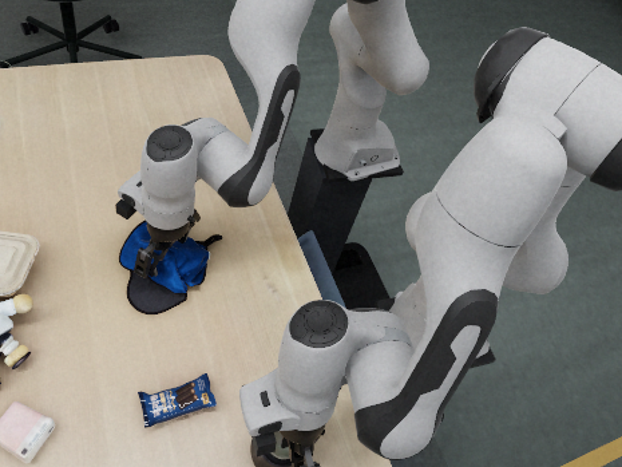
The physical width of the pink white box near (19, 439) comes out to 7.6 cm.
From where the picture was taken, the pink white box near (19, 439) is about 82.8 cm away.
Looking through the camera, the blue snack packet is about 90.4 cm away.
